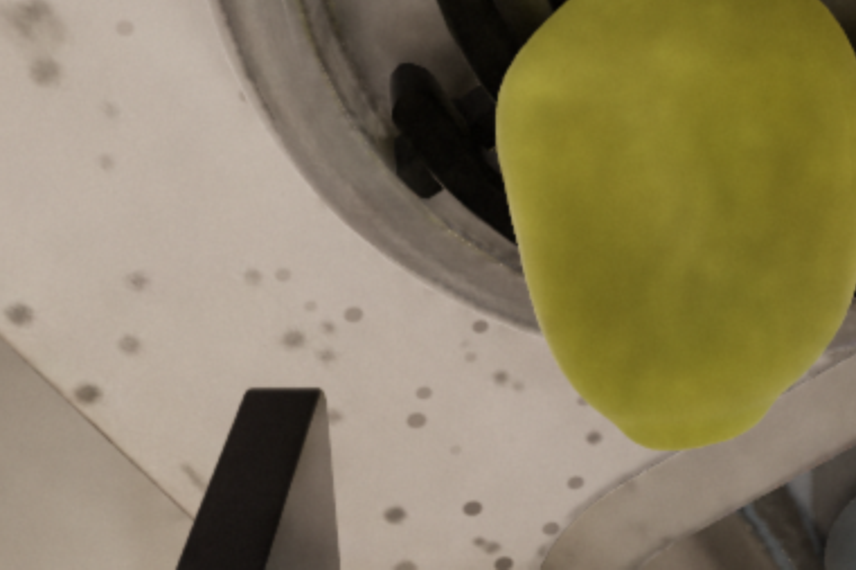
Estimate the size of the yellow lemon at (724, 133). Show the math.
True size ≈ 4.2 cm
Endpoints: (541, 330), (833, 16)
Size in the image = √((833 − 541)² + (330 − 16)²) = 429 px
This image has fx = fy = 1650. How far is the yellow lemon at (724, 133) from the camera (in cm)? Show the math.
Distance from the camera = focal length × true size ÷ size in the image = 1650 × 4.2 ÷ 429 = 16.2 cm
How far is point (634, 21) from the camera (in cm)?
15.7
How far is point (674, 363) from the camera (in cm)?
16.0
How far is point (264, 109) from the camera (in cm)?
18.7
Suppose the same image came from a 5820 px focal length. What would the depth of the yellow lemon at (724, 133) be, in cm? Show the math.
Distance from the camera = focal length × true size ÷ size in the image = 5820 × 4.2 ÷ 429 = 57.0 cm
